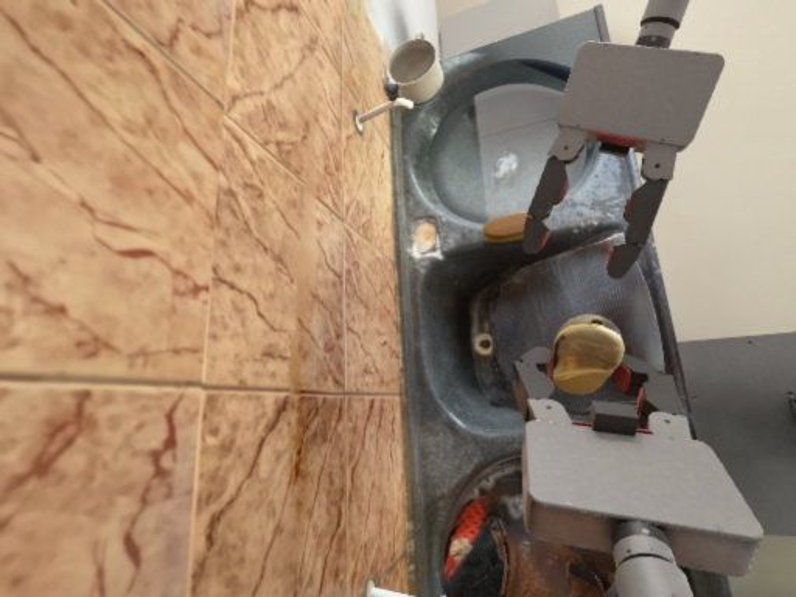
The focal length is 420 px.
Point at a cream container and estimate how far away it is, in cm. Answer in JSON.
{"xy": [428, 80], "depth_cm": 111.3}
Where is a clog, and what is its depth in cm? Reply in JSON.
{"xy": [579, 339], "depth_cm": 54.6}
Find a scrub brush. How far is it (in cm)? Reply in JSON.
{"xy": [506, 224], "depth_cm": 98.4}
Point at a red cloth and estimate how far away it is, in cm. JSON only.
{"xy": [462, 541], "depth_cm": 93.9}
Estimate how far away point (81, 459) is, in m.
0.299
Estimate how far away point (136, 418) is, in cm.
34.2
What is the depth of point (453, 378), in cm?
109.1
